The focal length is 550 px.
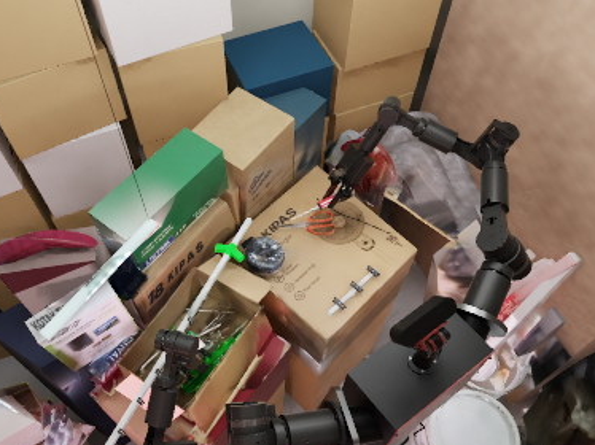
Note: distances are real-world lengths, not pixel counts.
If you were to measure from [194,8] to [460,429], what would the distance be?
188.0 cm

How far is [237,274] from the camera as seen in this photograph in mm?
1865

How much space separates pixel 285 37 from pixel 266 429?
5.067 ft

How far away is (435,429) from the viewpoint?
2.26 metres

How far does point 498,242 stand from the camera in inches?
57.34

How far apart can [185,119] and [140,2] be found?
0.49 m

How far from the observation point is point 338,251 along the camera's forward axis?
2.02 m

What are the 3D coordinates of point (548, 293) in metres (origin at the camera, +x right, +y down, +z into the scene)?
(0.890, 0.254, 2.026)

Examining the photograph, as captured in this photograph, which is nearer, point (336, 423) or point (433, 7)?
point (336, 423)

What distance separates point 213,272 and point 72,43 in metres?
0.81

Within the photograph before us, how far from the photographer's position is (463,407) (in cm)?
232.5

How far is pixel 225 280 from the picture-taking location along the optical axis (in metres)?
1.82

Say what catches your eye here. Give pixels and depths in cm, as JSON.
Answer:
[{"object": "white pole", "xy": [129, 410], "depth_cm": 154.6}, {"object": "open brown box", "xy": [237, 290], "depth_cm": 180.6}]

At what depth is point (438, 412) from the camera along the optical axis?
90.57 inches

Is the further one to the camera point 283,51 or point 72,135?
point 283,51

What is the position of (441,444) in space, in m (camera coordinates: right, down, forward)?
(0.581, 0.898, 2.234)

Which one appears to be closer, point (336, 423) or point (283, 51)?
point (336, 423)

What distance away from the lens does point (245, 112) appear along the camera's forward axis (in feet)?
6.41
